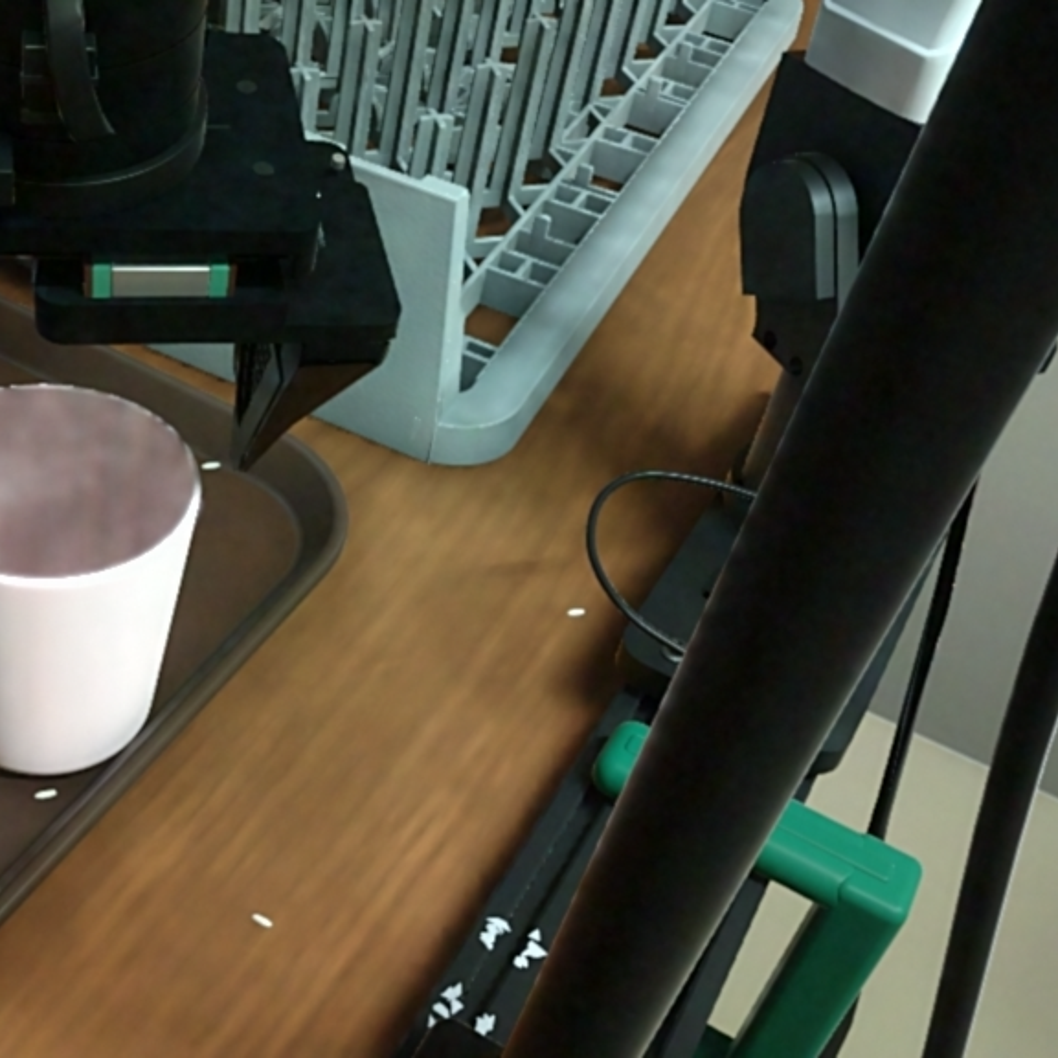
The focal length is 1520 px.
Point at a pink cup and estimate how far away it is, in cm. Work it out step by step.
Location: (100, 524)
Opposite edges: (16, 385), (113, 752)
Size in the image = √((113 - 16)² + (752 - 385)²) = 380 px
Physical size ≈ 10.1 cm
Distance from the camera = focal length · physical size / size in the image = 1520 · 10.1 / 380 = 40.4 cm
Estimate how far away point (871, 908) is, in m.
0.383
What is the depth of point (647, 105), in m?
0.747
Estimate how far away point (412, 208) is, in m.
0.486
